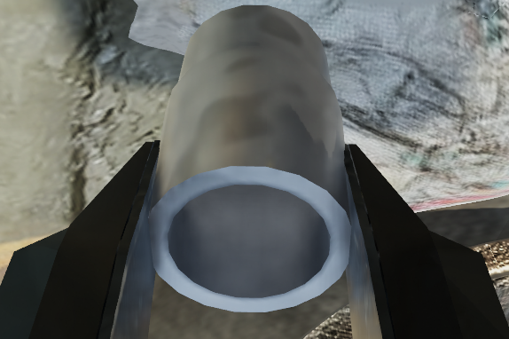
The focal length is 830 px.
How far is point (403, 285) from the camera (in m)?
0.085
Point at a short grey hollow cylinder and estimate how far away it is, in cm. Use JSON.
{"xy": [227, 171], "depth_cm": 10.0}
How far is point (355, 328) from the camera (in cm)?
10.1
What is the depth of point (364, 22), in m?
0.350
